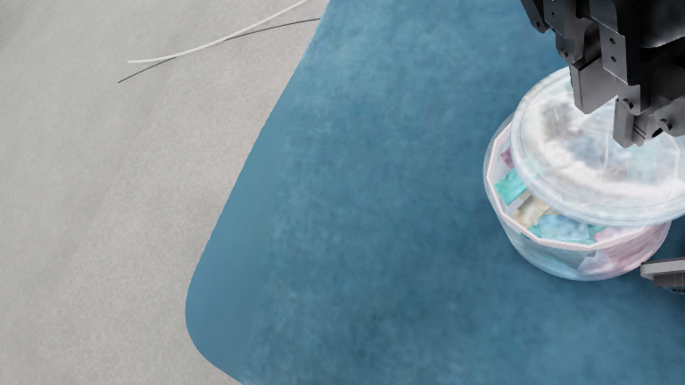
pixel [633, 101] distance from viewpoint: 18.7 cm.
distance camera to pixel [654, 274]: 25.3 cm.
depth difference (pixel [668, 125] farther than pixel [636, 15]): 2.4 cm.
distance from camera to pixel [613, 56]: 16.9 cm.
nearest pick (pixel [644, 36], pixel [655, 102]): Pixel [644, 36].
